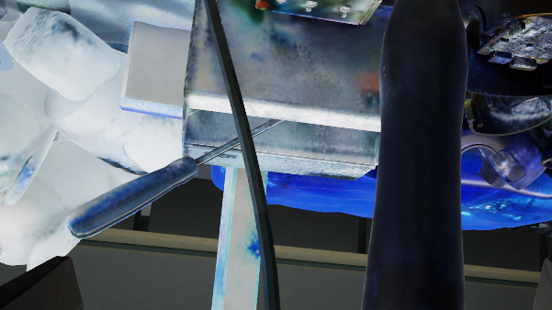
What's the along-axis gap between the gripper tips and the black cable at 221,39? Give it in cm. In the gripper's forward direction, the gap from the tips to the black cable at 221,39 measures 12.6 cm.
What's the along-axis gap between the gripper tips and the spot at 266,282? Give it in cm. In the gripper's forward direction, the gap from the tips to the spot at 266,282 measures 5.7 cm.
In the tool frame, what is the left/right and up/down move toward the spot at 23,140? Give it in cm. Aligning the claw with the spot at 23,140 in the gripper's own frame takes 22.3 cm to the left and 14.4 cm down.
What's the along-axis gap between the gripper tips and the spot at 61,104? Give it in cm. In the gripper's forward direction, the gap from the tips to the spot at 61,104 measures 33.9 cm.
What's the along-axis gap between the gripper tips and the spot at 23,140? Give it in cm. In the gripper's forward direction, the gap from the tips to the spot at 23,140 measures 32.1 cm.
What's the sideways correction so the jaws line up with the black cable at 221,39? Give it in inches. The side offset from the fingertips to the black cable at 221,39 works out to 1.3 in to the left.
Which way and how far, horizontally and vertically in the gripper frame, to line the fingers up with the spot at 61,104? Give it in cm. To center the spot at 61,104 on the tool axis, the gripper moves 19.5 cm to the left and 12.0 cm down.
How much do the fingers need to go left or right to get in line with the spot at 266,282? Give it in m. Compared with the fingertips, the spot at 266,282 sits off to the side by 0.012 m to the left.
